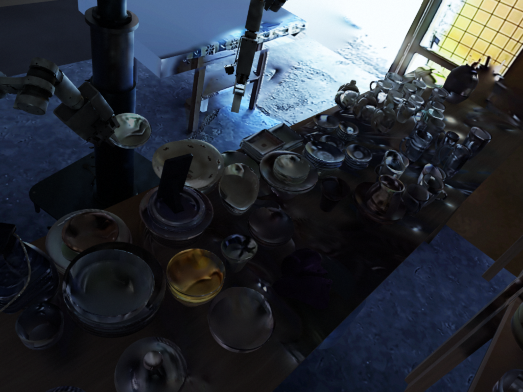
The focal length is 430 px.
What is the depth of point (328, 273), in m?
1.213
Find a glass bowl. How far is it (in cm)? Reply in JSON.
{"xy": [131, 282], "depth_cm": 97.4}
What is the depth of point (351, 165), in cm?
157.1
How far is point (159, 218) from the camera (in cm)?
111.5
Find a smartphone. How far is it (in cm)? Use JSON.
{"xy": [180, 162], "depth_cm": 105.6}
